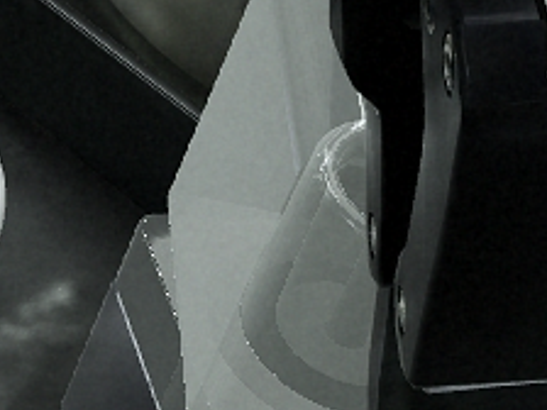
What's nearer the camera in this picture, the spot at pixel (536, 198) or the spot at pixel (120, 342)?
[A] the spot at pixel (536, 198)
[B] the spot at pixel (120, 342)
[A]
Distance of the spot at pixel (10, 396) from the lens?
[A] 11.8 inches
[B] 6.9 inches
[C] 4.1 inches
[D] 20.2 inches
[D]
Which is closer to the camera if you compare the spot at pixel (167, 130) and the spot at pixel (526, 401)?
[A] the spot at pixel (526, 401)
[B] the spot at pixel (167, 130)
[A]
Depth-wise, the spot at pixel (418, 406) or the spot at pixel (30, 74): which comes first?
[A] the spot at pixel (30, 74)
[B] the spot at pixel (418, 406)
[B]
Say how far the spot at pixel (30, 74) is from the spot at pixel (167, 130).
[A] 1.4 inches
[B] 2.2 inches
[A]
